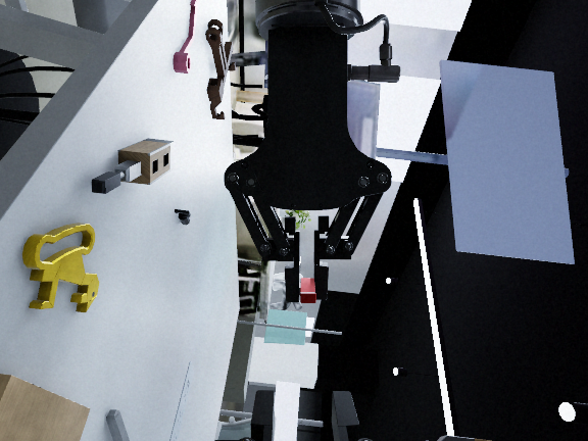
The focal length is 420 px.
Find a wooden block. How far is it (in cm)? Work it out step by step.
Location: (133, 164)
Edges: (128, 146), (136, 183)
Apparent size = √((136 - 128)² + (183 - 146)²) = 38 px
Physical size ≈ 3.4 cm
Depth = focal length × physical size / apparent size = 420 × 3.4 / 38 = 37.6 cm
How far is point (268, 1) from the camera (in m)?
0.209
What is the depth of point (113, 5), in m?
0.873
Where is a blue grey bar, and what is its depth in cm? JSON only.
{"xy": [112, 421], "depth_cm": 40.0}
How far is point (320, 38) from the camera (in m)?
0.219
